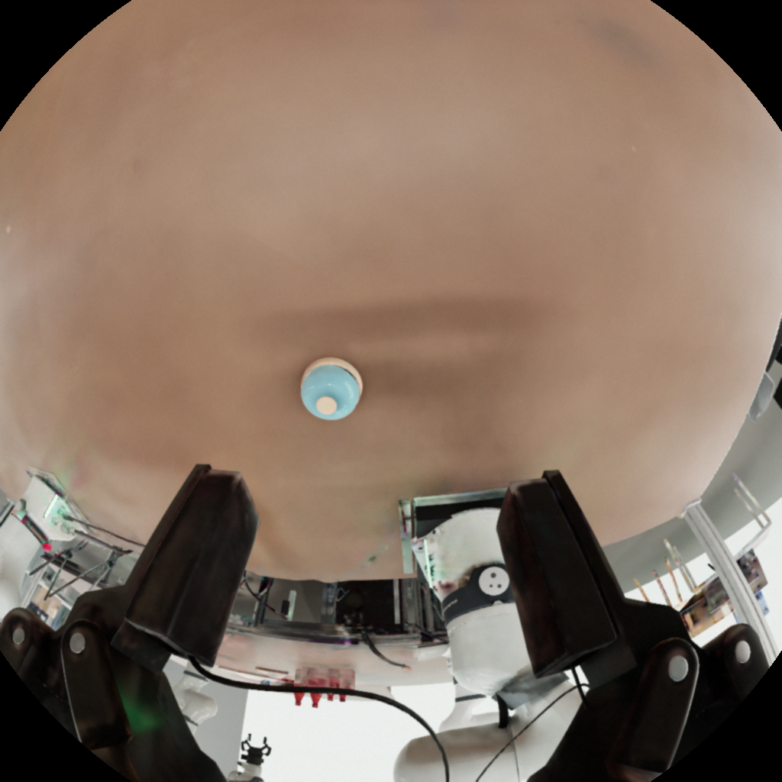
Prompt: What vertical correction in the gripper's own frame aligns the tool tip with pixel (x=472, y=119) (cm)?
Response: The up/down move of the end effector in its own frame that lines it up with pixel (x=472, y=119) is 17.8 cm up.

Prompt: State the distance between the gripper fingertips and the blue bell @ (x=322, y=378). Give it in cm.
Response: The blue bell @ (x=322, y=378) is 22.7 cm away.

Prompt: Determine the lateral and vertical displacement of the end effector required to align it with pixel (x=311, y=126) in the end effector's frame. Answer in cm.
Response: Move the gripper 6.6 cm left and 17.0 cm up.

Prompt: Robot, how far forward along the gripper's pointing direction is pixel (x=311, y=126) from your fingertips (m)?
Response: That'd be 0.225 m.

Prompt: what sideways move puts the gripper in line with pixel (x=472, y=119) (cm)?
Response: Something like 7.5 cm right.

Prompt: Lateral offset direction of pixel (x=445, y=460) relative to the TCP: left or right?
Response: Should be right.

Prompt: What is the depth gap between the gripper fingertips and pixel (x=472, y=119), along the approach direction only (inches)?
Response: 8.9 in in the pointing direction.

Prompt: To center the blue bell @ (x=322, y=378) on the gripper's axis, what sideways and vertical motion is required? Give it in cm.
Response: You'd move 6.2 cm left and 6.9 cm down.

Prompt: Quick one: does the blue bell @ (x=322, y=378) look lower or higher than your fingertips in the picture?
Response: In the picture, the blue bell @ (x=322, y=378) appears higher than the fingertips.

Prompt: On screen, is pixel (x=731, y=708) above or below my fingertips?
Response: Pixel (x=731, y=708) appears below the fingertips in the 2D image.

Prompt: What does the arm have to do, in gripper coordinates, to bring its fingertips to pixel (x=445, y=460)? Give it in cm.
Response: Using the gripper's own axes, the move from the fingertips to pixel (x=445, y=460) is 7.3 cm right, 20.1 cm down and 24.4 cm forward.

